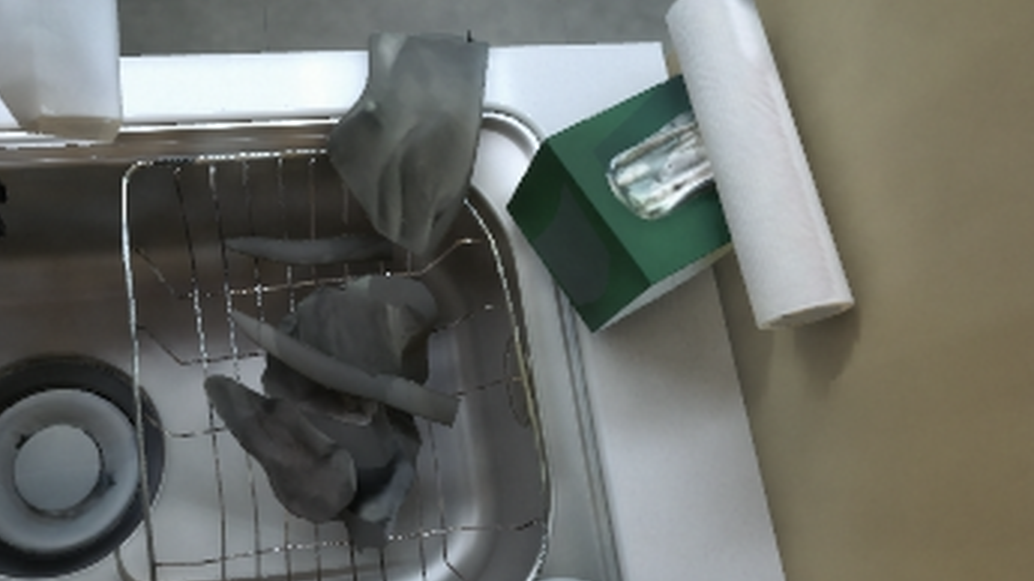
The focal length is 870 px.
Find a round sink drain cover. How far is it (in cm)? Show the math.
Position in the image: (55, 477)
Edge pixels: (55, 389), (55, 554)
Span in pixels = 554 - 389 = 165 px
Actual span ≈ 14.4 cm
Distance = focal length × actual span / span in pixels = 870 × 14.4 / 165 = 75.9 cm
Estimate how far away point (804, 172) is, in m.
0.52
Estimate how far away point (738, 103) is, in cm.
52.9
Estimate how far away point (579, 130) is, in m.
0.57
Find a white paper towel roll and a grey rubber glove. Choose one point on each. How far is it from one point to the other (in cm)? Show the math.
White paper towel roll: pixel (756, 148), depth ≈ 52.1 cm
Grey rubber glove: pixel (415, 103), depth ≈ 68.2 cm
Gap across the image ≈ 22.1 cm
Depth gap = 68.2 - 52.1 = 16.1 cm
Straight-line distance = √(gap across the image² + depth gap²) = √(22.1² + 16.1²) = 27.3 cm
